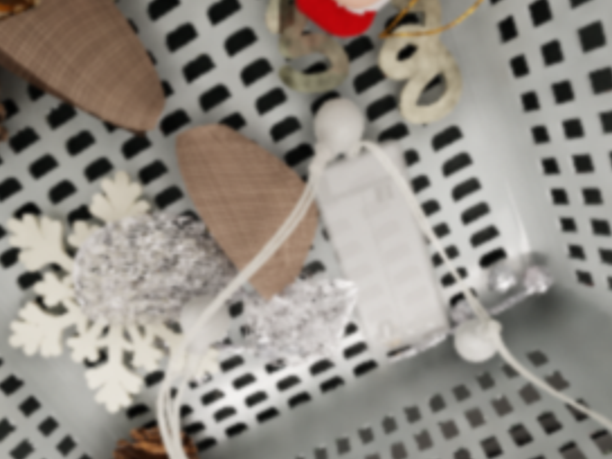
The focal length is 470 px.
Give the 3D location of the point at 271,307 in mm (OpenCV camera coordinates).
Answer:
(-11, 29, 160)

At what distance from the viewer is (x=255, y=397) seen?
19.6 cm

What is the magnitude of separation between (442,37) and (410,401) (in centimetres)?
12.9

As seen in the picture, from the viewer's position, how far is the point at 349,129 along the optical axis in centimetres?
15.9

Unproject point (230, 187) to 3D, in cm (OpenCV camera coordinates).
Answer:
(-2.3, -1.0, 16.0)

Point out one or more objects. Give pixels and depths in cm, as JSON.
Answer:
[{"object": "white ornament", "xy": [334, 124], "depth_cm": 15.8}]

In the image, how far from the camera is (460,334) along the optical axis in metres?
0.17

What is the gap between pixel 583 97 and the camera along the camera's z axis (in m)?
0.14

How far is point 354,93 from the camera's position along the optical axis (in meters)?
0.17

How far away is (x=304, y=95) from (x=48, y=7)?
0.07m

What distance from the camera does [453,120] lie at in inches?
6.82

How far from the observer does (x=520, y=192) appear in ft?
0.57

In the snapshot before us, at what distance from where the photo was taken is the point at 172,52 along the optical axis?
17.5 cm
